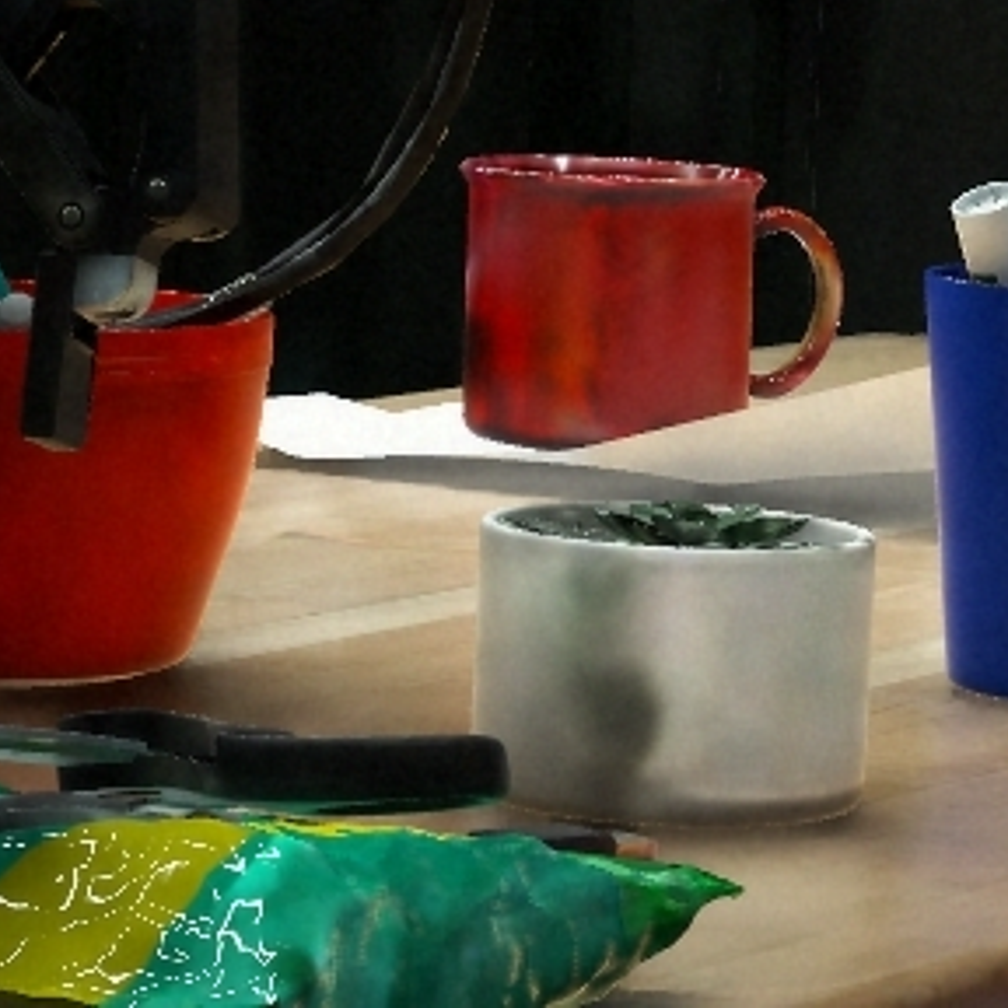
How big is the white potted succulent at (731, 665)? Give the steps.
True size ≈ 8.0 cm
Opposite edges: (472, 654), (871, 672)
Size in the image = √((871 − 472)² + (672 − 654)²) = 399 px
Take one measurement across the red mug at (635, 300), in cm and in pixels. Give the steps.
True size ≈ 11.1 cm
Opposite edges: (465, 303), (842, 298)
Size in the image = √((842 − 465)² + (303 − 298)²) = 377 px
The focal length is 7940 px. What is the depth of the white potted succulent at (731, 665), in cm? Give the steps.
Distance = focal length × true size / size in the image = 7940 × 8.0 / 399 = 159.2 cm
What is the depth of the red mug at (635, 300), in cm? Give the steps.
Distance = focal length × true size / size in the image = 7940 × 11.1 / 377 = 233.8 cm
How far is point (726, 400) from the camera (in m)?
2.283
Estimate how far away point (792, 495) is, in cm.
221.2
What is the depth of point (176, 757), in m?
1.266
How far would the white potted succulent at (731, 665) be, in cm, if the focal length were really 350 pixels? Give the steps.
Distance = focal length × true size / size in the image = 350 × 8.0 / 399 = 7.0 cm
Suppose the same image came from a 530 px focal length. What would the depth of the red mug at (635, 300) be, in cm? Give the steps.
Distance = focal length × true size / size in the image = 530 × 11.1 / 377 = 15.6 cm
